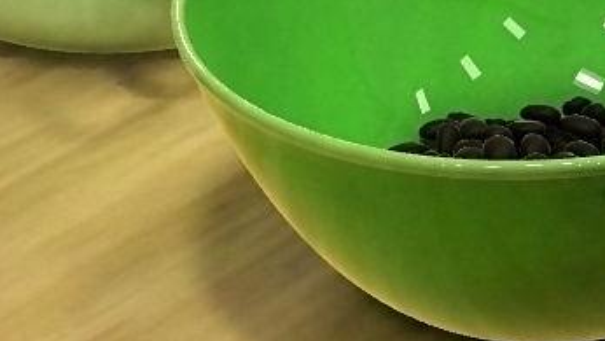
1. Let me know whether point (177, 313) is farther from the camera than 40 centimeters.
yes
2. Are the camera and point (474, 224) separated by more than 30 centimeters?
yes
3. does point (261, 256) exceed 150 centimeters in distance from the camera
no
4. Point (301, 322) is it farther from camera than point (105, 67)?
no
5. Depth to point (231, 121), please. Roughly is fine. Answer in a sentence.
The camera is 65 centimeters from point (231, 121).
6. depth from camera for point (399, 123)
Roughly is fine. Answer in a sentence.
It's about 74 centimeters away.
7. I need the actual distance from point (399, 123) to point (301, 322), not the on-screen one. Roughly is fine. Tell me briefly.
~6 centimeters
